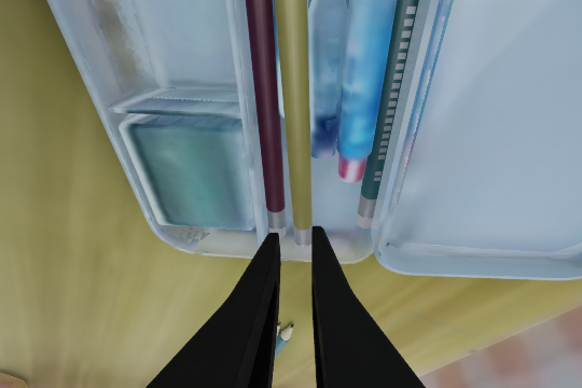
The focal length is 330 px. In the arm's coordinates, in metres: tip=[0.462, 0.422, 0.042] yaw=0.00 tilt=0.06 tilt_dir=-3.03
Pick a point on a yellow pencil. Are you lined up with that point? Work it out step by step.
Yellow pencil: pixel (301, 156)
Where the gripper would land: (299, 213)
Offset right in the image ≈ 0.001 m
Offset up in the image ≈ 0.025 m
Image right, in the arm's axes = (cos(yaw), sin(yaw)) = (cos(0.00), sin(0.00)) = (1.000, 0.000)
Image up, in the arm's axes = (-sin(yaw), cos(yaw)) = (0.000, 1.000)
Move = offset right · image right + offset up · image up = 0.001 · (1.000, 0.000) + 0.025 · (0.000, 1.000) = (0.001, 0.025) m
Target = tip + move = (0.462, 0.422) + (0.001, 0.025) = (0.463, 0.447) m
Length of the move = √(0.001² + 0.025²) = 0.025 m
Lined up (within 0.02 m)? 0.025 ≥ 0.02, so no
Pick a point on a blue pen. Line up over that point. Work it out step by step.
Blue pen: pixel (362, 66)
Where the gripper would land: (299, 213)
Offset right in the image ≈ 0.017 m
Offset up in the image ≈ 0.052 m
Image right, in the arm's axes = (cos(yaw), sin(yaw)) = (cos(0.00), sin(0.00)) = (1.000, 0.000)
Image up, in the arm's axes = (-sin(yaw), cos(yaw)) = (0.000, 1.000)
Move = offset right · image right + offset up · image up = 0.017 · (1.000, 0.000) + 0.052 · (0.000, 1.000) = (0.017, 0.052) m
Target = tip + move = (0.462, 0.422) + (0.017, 0.052) = (0.479, 0.474) m
Length of the move = √(0.017² + 0.052²) = 0.055 m
Lined up before the move (within 0.02 m)? 0.055 ≥ 0.02, so no
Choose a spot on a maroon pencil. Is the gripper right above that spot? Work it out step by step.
Maroon pencil: pixel (258, 26)
Where the gripper would land: (299, 213)
Offset right in the image ≈ -0.010 m
Offset up in the image ≈ 0.060 m
Image right, in the arm's axes = (cos(yaw), sin(yaw)) = (cos(0.00), sin(0.00)) = (1.000, 0.000)
Image up, in the arm's axes = (-sin(yaw), cos(yaw)) = (0.000, 1.000)
Move = offset right · image right + offset up · image up = -0.010 · (1.000, 0.000) + 0.060 · (0.000, 1.000) = (-0.010, 0.060) m
Target = tip + move = (0.462, 0.422) + (-0.010, 0.060) = (0.452, 0.482) m
Length of the move = √((-0.010)² + 0.060²) = 0.061 m
Lined up (within 0.02 m)? 0.061 ≥ 0.02, so no
